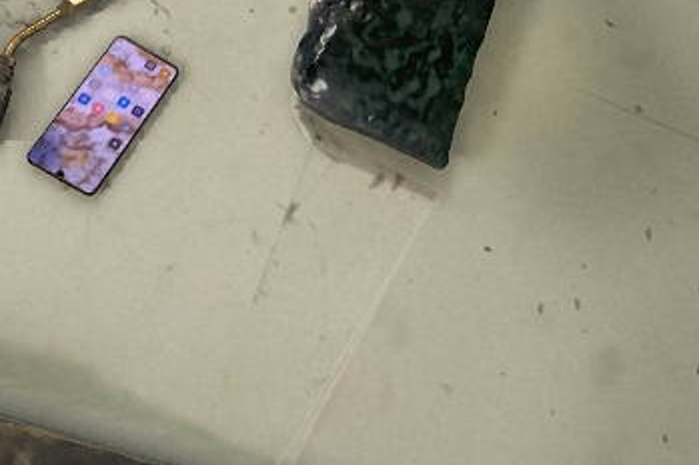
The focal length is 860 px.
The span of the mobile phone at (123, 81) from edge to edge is 8 cm.
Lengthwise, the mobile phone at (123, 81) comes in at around 16 cm.
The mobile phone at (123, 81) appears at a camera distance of 88 cm.
